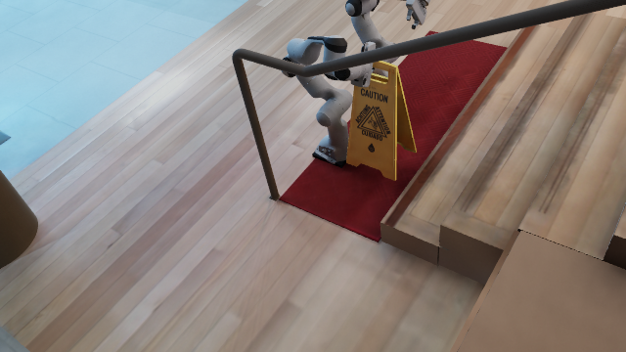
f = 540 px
Along the camera's viewing axis, the yellow caution sign at column 379, row 104 is nine feet out.
Along the camera's viewing axis, the spot at column 110, row 258 is nine feet out.
Along the camera's viewing axis, the spot at column 356, row 50 is thirteen feet out.
Along the camera's viewing axis, the spot at column 298, row 331 is eight feet out.
Along the camera's viewing axis, the spot at column 61, row 291 is nine feet out.
Along the camera's viewing axis, the spot at column 526, row 93 is nine feet out.
The direct distance between the yellow caution sign at column 379, row 104 and the spot at column 298, row 331 works out to four feet.
